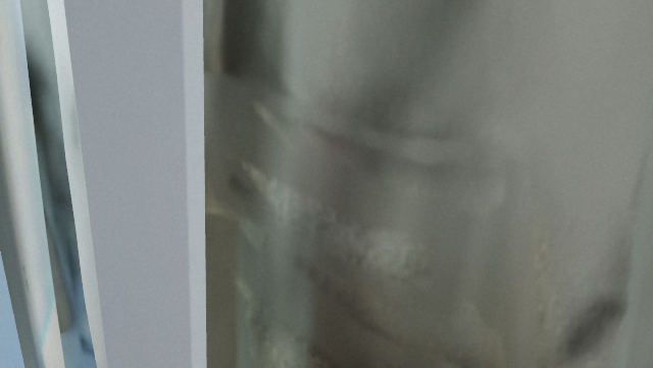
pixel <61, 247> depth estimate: 64.2 centimeters
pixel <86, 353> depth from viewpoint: 71.1 centimeters
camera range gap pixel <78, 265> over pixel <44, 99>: 8.8 centimeters
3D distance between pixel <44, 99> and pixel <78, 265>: 25.9 centimeters
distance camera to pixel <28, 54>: 53.9 centimeters
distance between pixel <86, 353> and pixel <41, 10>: 55.1 centimeters
